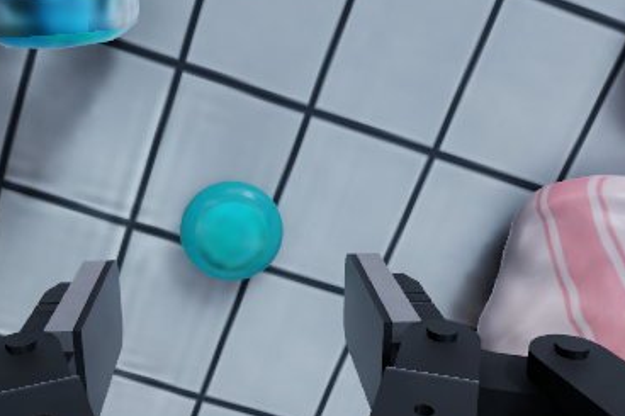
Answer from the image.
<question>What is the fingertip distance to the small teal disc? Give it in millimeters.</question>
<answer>My estimate: 39 mm.</answer>
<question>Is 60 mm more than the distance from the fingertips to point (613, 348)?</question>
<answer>No.</answer>
